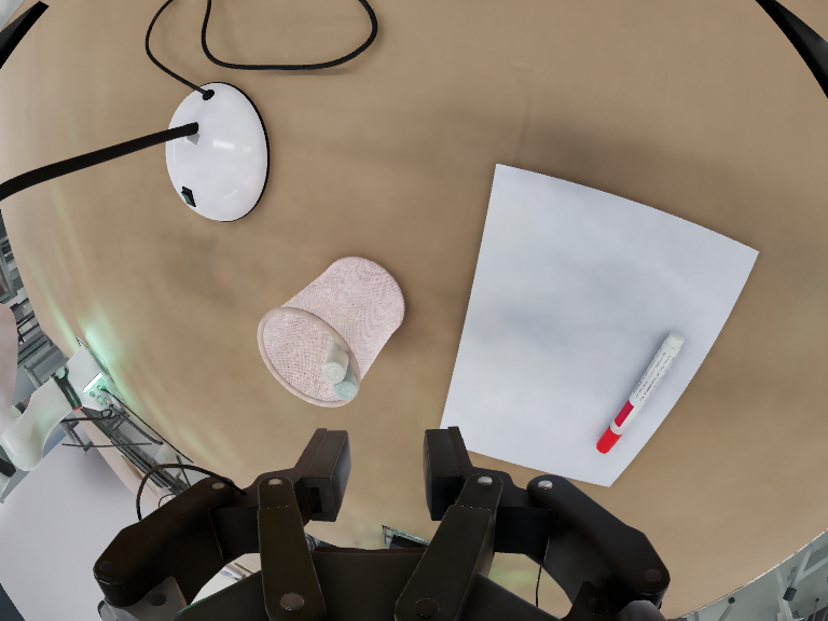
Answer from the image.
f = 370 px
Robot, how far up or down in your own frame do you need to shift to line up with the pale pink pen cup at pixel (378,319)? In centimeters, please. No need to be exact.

up: 5 centimeters

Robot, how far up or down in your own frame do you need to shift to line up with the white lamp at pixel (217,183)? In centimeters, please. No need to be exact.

up: 17 centimeters

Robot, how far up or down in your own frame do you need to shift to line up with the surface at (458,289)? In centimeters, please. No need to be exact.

up: 7 centimeters

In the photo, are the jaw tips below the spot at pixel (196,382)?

yes

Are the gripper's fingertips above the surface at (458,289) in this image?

no

